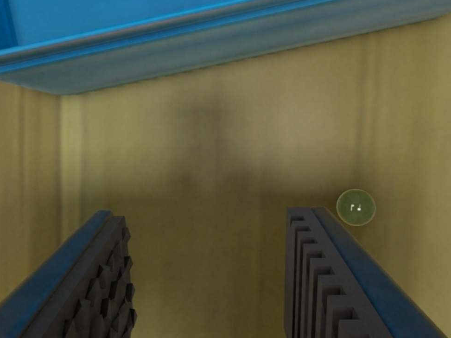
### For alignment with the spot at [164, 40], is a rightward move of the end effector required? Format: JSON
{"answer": false}

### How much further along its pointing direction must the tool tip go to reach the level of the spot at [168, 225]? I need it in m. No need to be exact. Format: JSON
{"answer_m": 0.09}

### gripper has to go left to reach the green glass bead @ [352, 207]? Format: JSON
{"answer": false}

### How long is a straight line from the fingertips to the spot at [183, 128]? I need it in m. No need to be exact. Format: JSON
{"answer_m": 0.09}

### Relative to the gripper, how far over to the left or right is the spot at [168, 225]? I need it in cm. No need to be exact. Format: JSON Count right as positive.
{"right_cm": -2}

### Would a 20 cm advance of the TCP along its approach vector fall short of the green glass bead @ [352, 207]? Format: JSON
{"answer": false}

